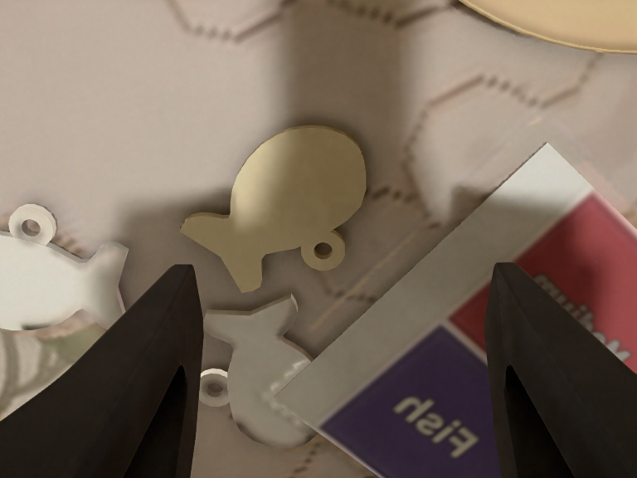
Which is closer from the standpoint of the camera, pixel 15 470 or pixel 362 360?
pixel 15 470

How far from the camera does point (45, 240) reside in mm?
160

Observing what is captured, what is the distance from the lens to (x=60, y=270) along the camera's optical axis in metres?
0.163

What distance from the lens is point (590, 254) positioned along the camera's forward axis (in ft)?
0.524

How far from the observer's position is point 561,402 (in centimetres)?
8.0

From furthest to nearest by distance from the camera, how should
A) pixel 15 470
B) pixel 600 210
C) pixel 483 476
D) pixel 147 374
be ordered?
pixel 483 476 → pixel 600 210 → pixel 147 374 → pixel 15 470

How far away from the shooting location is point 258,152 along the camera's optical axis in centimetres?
15.1

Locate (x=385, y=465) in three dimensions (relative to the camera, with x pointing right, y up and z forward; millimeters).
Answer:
(16, -55, 183)

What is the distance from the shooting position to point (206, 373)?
174 mm

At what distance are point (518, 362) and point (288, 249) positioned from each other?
0.240 feet

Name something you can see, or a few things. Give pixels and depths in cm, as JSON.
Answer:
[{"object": "white fish tag", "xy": [265, 359], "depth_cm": 17.1}, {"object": "pale yellow fish-shaped tag", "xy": [311, 192], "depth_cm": 15.4}]

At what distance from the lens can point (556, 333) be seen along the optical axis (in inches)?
3.41

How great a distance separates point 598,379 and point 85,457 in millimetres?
50

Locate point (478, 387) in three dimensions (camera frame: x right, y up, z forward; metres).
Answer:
(0.037, -0.034, 0.174)

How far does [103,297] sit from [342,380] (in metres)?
0.057

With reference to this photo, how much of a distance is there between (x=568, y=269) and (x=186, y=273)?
9.1 cm

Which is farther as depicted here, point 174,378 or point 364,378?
point 364,378

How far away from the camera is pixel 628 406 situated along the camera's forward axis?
0.072 m
